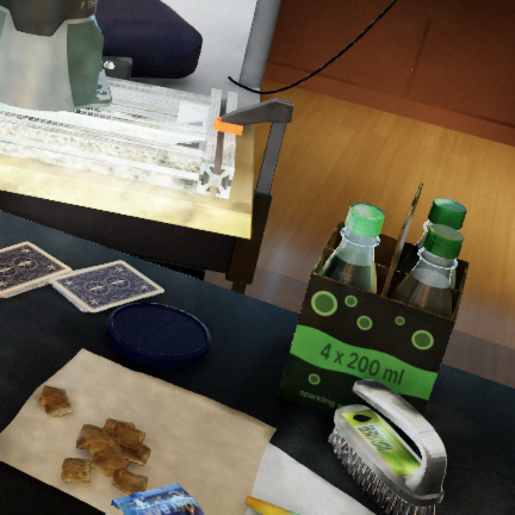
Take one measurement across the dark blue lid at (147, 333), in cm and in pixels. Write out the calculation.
Physical size ~ 8.8 cm
Endpoints: (106, 325), (209, 346)
Size in pixels = sqrt((209 - 106)**2 + (346 - 325)**2) = 105 px
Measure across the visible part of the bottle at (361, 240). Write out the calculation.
Physical size ~ 6.2 cm
Endpoints: (347, 283), (373, 205)
Size in pixels = sqrt((373 - 347)**2 + (283 - 205)**2) = 82 px
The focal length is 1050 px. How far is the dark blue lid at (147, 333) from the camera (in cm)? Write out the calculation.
Distance = focal length * physical size / size in pixels = 1050 * 8.8 / 105 = 88.0 cm
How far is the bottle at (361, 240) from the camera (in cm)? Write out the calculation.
Distance = focal length * physical size / size in pixels = 1050 * 6.2 / 82 = 79.4 cm
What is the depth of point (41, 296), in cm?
92.0
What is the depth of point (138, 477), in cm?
71.6
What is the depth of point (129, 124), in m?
1.259
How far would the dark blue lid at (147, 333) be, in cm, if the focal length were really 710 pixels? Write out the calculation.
Distance = focal length * physical size / size in pixels = 710 * 8.8 / 105 = 59.5 cm
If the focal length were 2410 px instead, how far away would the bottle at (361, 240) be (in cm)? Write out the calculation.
Distance = focal length * physical size / size in pixels = 2410 * 6.2 / 82 = 182.2 cm
